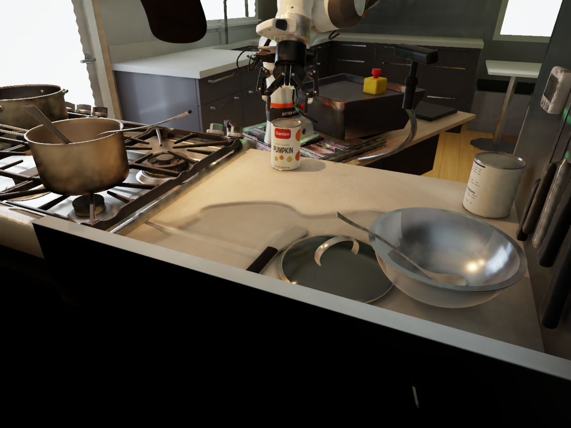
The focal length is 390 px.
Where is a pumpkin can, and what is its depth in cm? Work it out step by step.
Pixel: (287, 150)
Opposite edges: (286, 118), (286, 171)
Apparent size = 171 - 118 = 53 px
Actual size: about 13.5 cm
Depth = focal length * actual size / apparent size = 390 * 13.5 / 53 = 99.3 cm
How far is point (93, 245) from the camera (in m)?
0.511
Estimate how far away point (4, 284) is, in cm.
71.7
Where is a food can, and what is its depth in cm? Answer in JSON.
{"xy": [497, 175], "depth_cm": 73.2}
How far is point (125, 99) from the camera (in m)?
2.481
